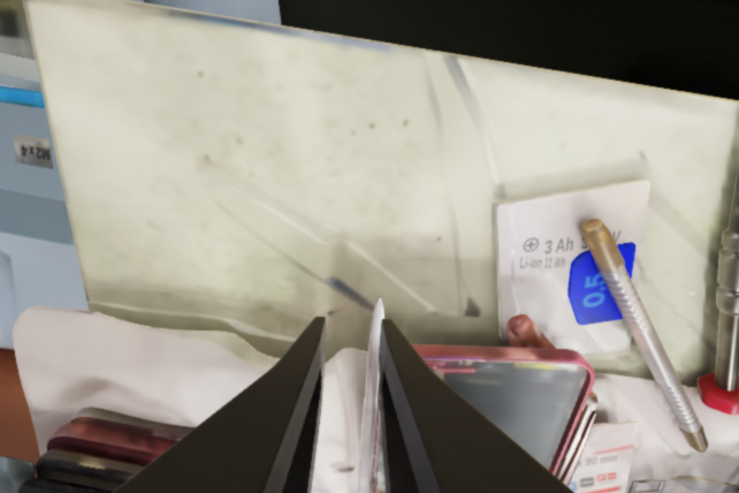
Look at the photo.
Prompt: What planar move lines the claw up with the white flat battery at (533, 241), no forward motion? In centimetres, please. Format: JSON Use signs: + is right and down.
Response: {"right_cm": 6.4, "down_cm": -1.4}

Prompt: What planar move lines the claw up with the surface at (738, 394), no forward motion? In centimetres, please. Format: JSON Use signs: + is right and down.
Response: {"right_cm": 15.6, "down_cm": 4.9}

Prompt: Robot self-check: advance 2 cm in gripper direction; still short of the white flat battery? Format: JSON
Response: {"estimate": true}

Prompt: find the forward offset of the surface at (738, 394) from the fingertips along the approach axis
In centimetres, please. Format: JSON
Response: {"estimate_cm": 2.2}

